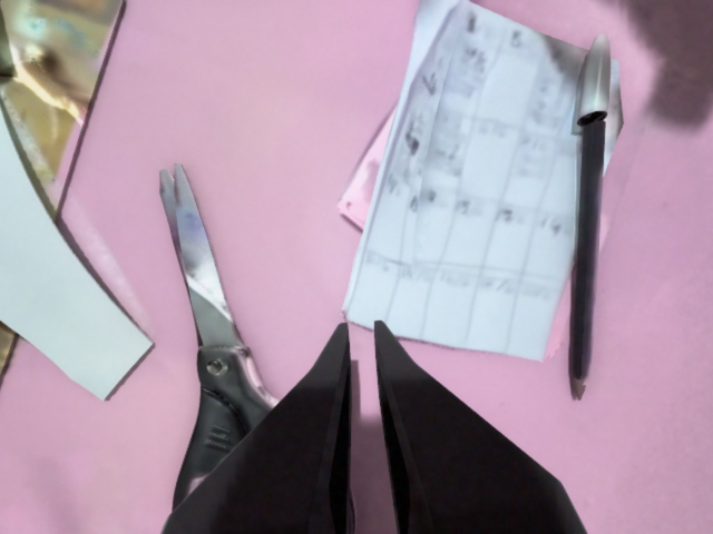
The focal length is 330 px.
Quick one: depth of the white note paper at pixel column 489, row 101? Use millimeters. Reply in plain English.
The depth is 159 millimetres.
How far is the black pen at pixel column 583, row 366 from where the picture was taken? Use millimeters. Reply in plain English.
It's about 160 millimetres away.
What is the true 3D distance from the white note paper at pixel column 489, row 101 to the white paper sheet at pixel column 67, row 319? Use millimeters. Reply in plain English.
That's roughly 226 millimetres.
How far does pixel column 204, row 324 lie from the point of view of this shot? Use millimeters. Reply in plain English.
Maybe 161 millimetres.
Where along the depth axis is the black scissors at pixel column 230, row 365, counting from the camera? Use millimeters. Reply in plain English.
It's roughly 159 millimetres from the lens.
